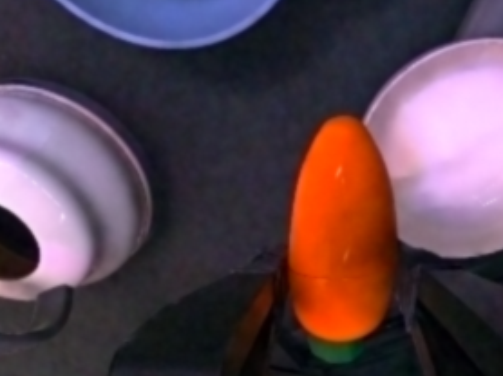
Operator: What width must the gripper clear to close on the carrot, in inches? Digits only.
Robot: 1.3
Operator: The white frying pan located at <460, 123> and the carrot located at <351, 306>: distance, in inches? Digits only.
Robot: 6.1
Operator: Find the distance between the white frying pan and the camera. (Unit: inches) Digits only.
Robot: 9.4
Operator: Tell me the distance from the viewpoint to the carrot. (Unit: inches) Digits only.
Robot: 5.1
